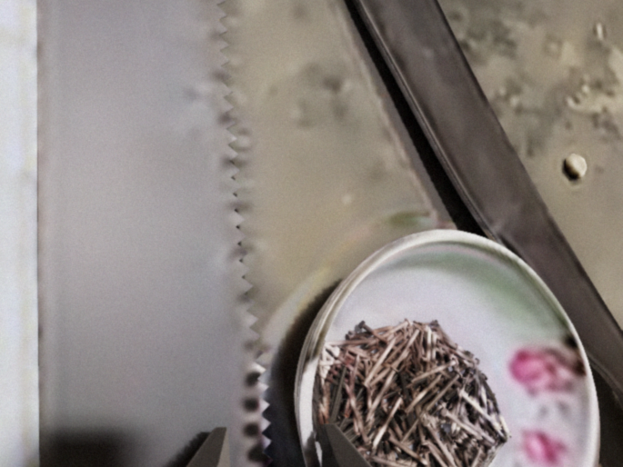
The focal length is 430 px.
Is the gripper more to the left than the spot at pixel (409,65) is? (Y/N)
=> Y
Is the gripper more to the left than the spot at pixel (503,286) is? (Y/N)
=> Y
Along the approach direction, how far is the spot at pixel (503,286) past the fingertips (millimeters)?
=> 47 millimeters
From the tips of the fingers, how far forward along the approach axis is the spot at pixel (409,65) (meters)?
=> 0.091 meters
